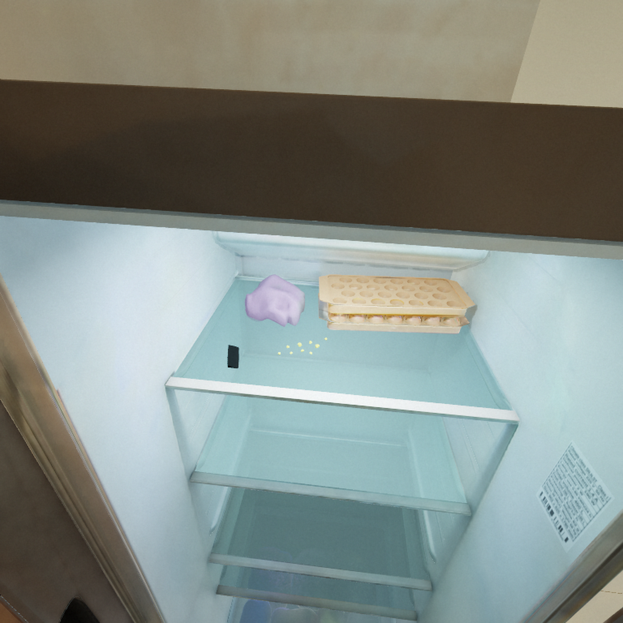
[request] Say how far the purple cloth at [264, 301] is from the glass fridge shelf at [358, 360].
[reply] 18.3 cm
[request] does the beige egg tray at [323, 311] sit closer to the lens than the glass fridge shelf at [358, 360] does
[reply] No
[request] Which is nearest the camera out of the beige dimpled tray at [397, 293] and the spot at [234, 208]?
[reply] The spot at [234, 208]
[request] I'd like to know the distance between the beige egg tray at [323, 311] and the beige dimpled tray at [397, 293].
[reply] 13.1 cm
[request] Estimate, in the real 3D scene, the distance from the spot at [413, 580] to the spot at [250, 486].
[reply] 41.1 cm
